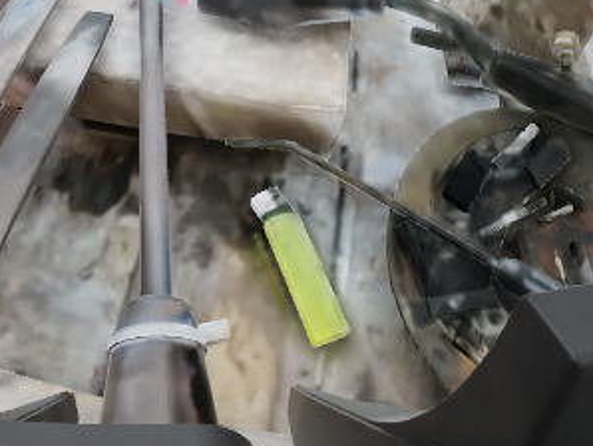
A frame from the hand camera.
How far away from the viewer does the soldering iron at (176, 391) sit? It's about 6.3 inches away.
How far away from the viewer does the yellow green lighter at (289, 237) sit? It's about 11.1 inches away.
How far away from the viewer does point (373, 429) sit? It's about 3.7 inches away.
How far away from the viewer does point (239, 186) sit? It's about 12.0 inches away.
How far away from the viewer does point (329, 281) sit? It's about 11.4 inches away.
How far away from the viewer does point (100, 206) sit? It's about 11.3 inches away.
